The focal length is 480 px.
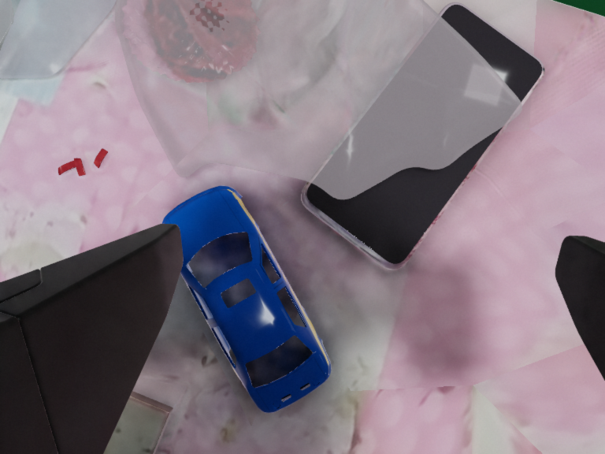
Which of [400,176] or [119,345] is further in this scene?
[400,176]

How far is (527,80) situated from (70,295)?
29.8 cm

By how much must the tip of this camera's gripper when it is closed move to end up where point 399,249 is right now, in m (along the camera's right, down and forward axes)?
(0.042, 0.007, 0.170)

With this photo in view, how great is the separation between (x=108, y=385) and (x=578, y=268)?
0.093 metres

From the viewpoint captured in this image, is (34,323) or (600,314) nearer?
(34,323)

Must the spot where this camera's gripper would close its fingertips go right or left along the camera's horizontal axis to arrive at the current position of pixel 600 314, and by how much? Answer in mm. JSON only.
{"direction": "right", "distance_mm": 42}

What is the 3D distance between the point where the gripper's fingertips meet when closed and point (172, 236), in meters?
0.043

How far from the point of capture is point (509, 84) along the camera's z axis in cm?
29.2

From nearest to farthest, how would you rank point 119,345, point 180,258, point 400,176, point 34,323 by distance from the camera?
point 34,323 < point 119,345 < point 180,258 < point 400,176

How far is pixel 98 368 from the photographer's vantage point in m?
0.079

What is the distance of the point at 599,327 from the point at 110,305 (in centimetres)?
9.0

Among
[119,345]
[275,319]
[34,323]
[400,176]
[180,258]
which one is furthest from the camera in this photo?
[400,176]

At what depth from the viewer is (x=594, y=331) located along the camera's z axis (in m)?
0.093

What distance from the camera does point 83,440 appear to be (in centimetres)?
7.6

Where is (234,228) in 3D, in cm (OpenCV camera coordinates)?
(-3.8, 0.1, 26.7)

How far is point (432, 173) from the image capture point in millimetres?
285

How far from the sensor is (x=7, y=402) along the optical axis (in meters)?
0.060

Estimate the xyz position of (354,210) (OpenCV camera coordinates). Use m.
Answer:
(0.030, -0.010, 0.282)

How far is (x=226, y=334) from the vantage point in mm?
248

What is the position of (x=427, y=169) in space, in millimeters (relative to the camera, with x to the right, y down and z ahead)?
(74, -34, 285)

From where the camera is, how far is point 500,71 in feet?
0.961

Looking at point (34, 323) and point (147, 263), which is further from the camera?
point (147, 263)

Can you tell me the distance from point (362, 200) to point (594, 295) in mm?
193

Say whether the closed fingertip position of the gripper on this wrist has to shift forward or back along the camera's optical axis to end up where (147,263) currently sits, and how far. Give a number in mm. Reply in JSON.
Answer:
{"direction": "back", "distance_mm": 18}

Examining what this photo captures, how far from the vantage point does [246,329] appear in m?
0.247

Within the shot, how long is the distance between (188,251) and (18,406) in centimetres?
20.5

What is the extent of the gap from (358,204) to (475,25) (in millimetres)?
134
